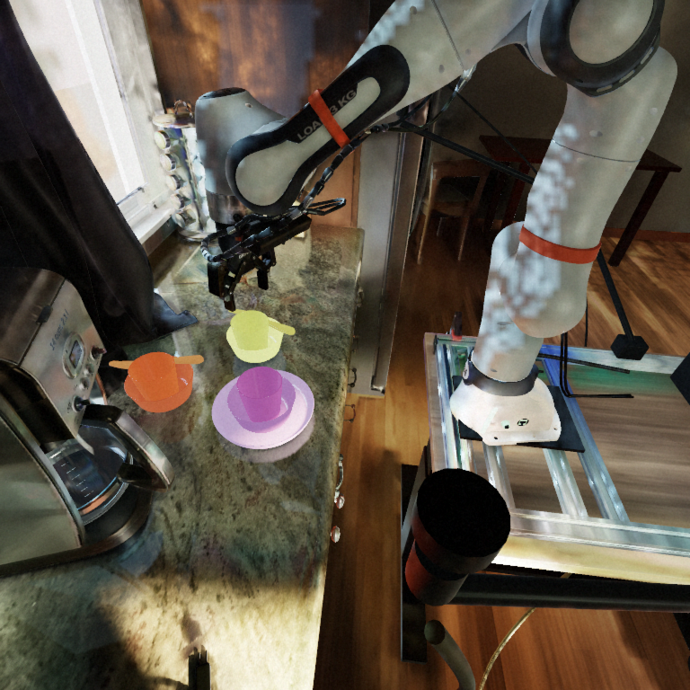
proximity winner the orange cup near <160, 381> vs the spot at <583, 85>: spot at <583, 85>
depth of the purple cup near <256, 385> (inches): 28.6
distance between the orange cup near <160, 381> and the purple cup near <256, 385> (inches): 6.4
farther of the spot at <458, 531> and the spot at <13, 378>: spot at <13, 378>
